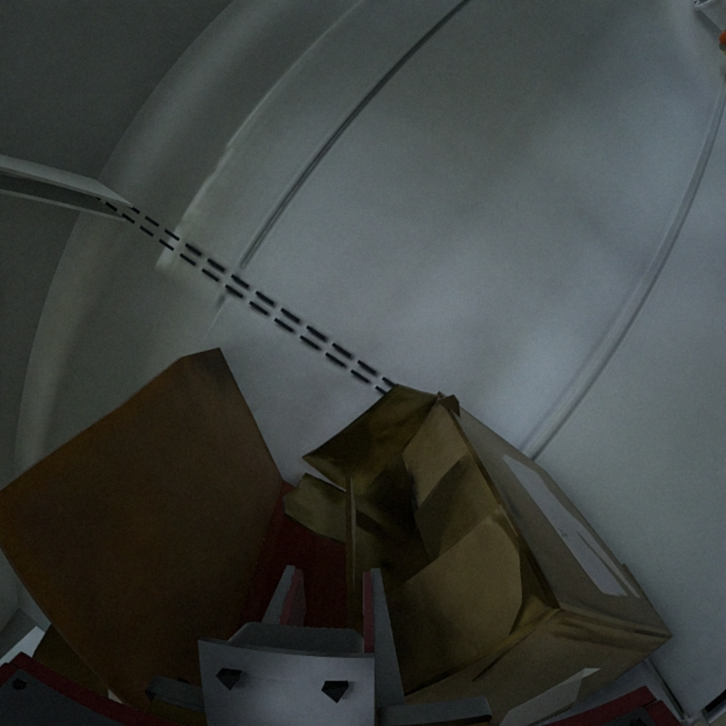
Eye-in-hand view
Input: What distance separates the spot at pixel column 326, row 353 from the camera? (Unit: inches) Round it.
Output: 12in
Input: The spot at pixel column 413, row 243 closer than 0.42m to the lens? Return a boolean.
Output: true
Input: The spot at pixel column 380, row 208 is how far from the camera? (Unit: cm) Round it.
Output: 27cm
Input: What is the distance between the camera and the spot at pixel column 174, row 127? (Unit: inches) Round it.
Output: 9in
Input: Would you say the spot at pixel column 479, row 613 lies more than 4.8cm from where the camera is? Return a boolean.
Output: true
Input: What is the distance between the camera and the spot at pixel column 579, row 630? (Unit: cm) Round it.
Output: 8cm
